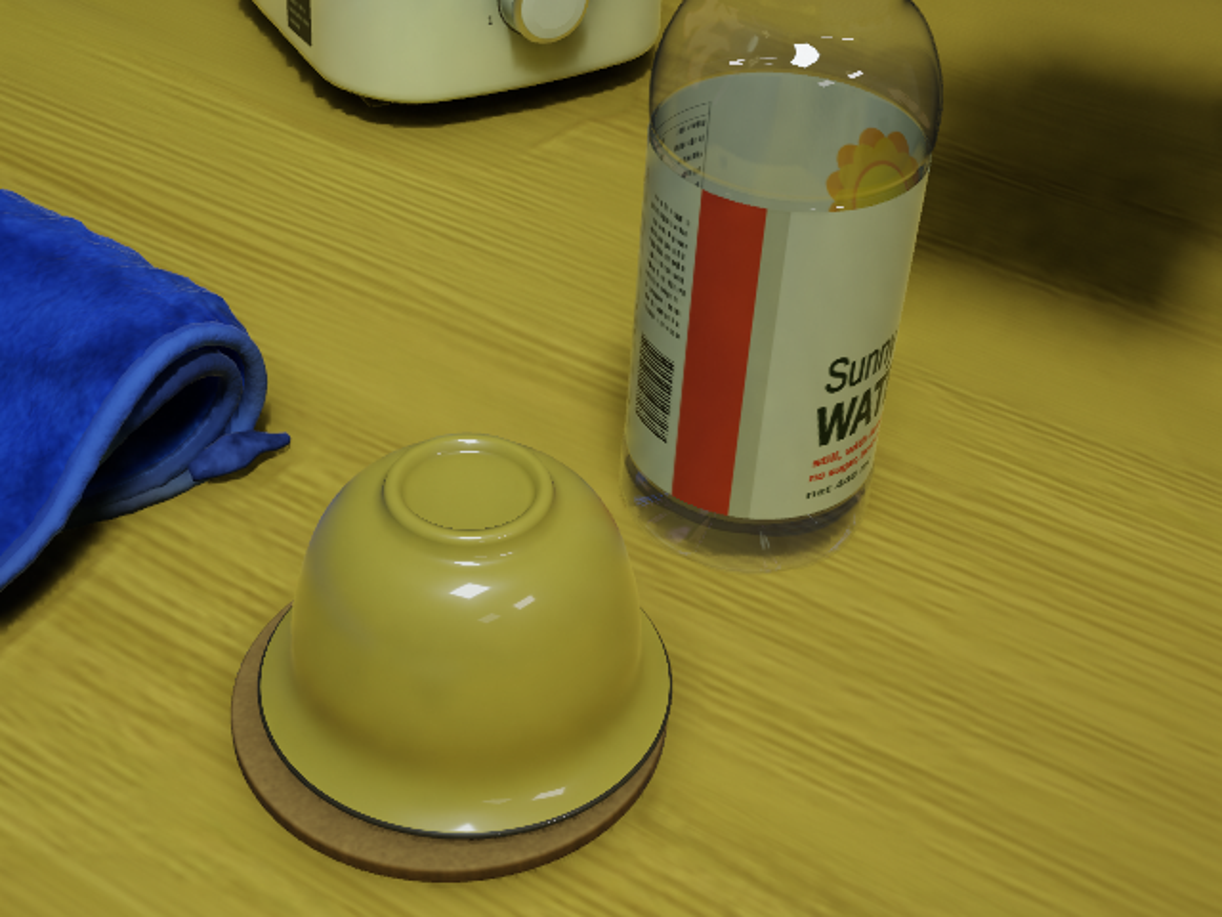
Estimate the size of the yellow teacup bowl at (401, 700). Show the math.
Actual size: about 8.1 cm
Edges: (404, 832), (559, 462)
Size in pixels = sqrt((559 - 404)^2 + (832 - 462)^2) = 401 px
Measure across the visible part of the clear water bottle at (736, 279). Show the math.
Actual size: about 6.0 cm
Edges: (637, 272), (904, 293)
Size in pixels = sqrt((904 - 637)^2 + (293 - 272)^2) = 268 px
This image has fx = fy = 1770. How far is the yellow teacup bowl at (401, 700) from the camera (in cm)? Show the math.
Distance = focal length * actual size / size in pixels = 1770 * 8.1 / 401 = 35.8 cm
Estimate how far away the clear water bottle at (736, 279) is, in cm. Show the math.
Distance = focal length * actual size / size in pixels = 1770 * 6.0 / 268 = 39.6 cm
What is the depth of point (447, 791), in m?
0.36
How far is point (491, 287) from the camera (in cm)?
52.0
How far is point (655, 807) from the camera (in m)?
0.37
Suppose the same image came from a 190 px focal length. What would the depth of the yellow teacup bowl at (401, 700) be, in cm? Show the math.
Distance = focal length * actual size / size in pixels = 190 * 8.1 / 401 = 3.8 cm
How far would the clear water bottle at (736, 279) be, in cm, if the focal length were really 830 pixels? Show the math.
Distance = focal length * actual size / size in pixels = 830 * 6.0 / 268 = 18.6 cm
